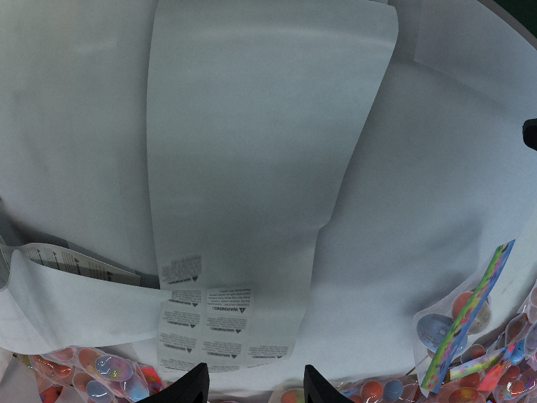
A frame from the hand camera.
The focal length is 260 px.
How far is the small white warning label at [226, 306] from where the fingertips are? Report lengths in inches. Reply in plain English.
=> The separation between the fingertips and the small white warning label at [226, 306] measures 1.8 inches.
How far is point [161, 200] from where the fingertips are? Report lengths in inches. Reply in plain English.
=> The separation between the fingertips and point [161, 200] measures 3.8 inches.
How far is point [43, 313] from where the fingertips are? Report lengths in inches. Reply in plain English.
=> The separation between the fingertips and point [43, 313] measures 7.0 inches.
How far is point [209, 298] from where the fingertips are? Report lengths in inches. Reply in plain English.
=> The separation between the fingertips and point [209, 298] measures 2.0 inches.
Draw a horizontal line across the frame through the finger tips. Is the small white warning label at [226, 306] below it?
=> No.
